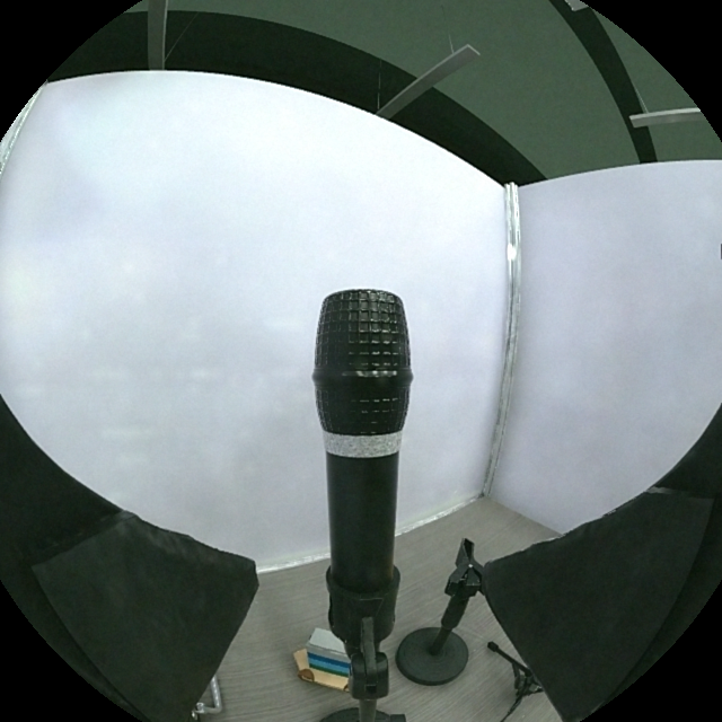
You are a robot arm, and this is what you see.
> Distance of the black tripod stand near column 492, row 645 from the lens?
about 0.254 metres
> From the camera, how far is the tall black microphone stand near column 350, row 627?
about 0.107 metres
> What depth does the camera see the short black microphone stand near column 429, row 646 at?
about 0.269 metres
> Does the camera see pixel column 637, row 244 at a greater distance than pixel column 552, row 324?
no
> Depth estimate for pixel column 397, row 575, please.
about 0.125 metres
